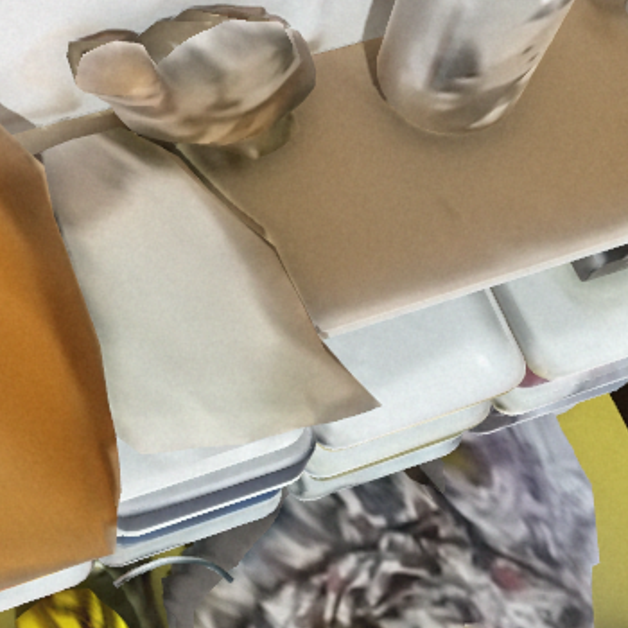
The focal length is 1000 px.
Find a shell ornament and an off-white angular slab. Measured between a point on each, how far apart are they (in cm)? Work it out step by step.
Shell ornament: at (235, 70), depth ≈ 34.9 cm
Off-white angular slab: at (203, 379), depth ≈ 34.2 cm
Gap across the image ≈ 10.7 cm
Depth gap = 34.9 − 34.2 = 0.7 cm
Distance = √(gap across the image² + depth gap²) = √(10.7² + 0.7²) = 10.7 cm
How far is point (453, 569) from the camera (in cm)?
62.0
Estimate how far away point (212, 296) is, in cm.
35.3
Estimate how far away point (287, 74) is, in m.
0.366
